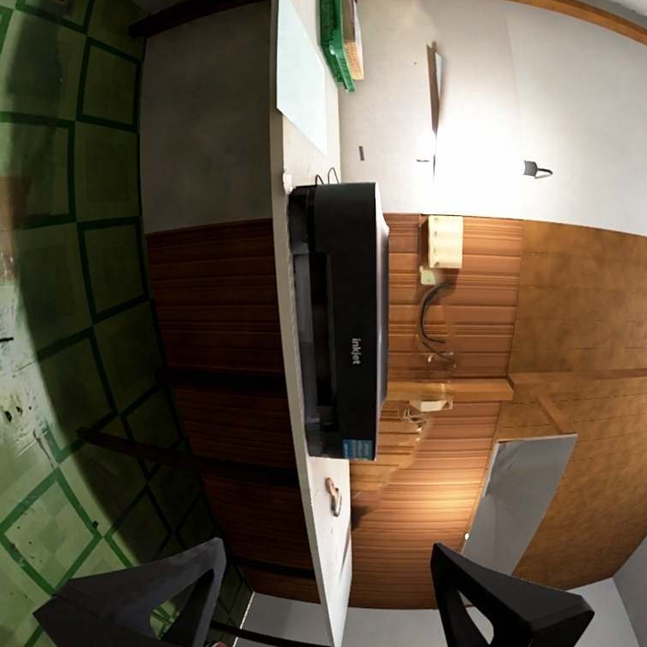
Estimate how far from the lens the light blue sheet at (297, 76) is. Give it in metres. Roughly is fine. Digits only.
0.39
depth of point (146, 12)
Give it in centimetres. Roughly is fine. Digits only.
72
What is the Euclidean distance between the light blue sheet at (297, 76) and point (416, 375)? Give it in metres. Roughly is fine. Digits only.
0.87
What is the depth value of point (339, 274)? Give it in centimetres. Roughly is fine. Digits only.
41
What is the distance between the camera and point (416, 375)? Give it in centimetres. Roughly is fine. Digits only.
100
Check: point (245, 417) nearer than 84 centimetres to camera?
no
